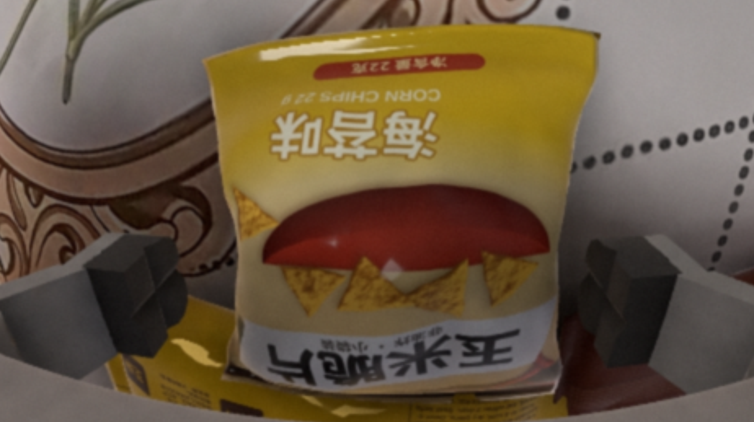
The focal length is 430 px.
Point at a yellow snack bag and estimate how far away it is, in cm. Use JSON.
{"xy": [348, 235], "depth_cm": 6.8}
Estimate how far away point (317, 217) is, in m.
0.069
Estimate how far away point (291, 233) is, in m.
0.069
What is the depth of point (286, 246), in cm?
7.0
